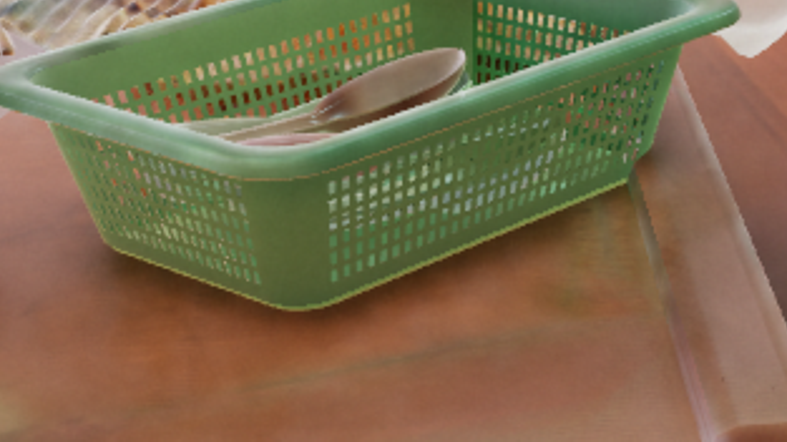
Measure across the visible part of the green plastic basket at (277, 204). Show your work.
Physical size ≈ 20.1 cm
Opposite edges: (88, 206), (731, 26)
Apparent size = sqrt((731 - 88)^2 + (206 - 26)^2) = 668 px
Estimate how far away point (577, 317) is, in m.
0.631
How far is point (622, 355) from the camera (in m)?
0.605
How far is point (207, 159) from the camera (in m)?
0.608
